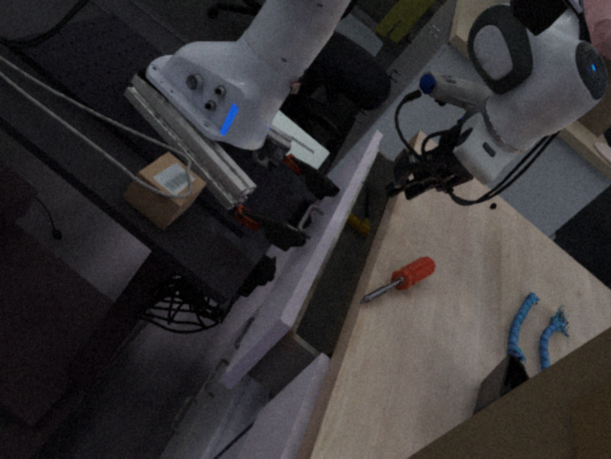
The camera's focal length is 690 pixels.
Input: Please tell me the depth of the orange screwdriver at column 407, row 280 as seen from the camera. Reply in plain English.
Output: Approximately 955 mm.
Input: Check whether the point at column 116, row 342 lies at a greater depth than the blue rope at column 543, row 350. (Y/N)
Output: Y
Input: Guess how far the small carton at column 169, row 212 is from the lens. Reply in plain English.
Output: Depth: 944 mm.
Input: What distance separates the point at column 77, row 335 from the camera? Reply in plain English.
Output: About 1517 mm.
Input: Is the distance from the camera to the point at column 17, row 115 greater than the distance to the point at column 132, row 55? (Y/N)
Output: N
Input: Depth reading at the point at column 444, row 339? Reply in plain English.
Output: Roughly 956 mm from the viewpoint.
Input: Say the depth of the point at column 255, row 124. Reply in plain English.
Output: That's 1097 mm.
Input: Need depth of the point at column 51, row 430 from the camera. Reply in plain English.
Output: I'd estimate 1348 mm.
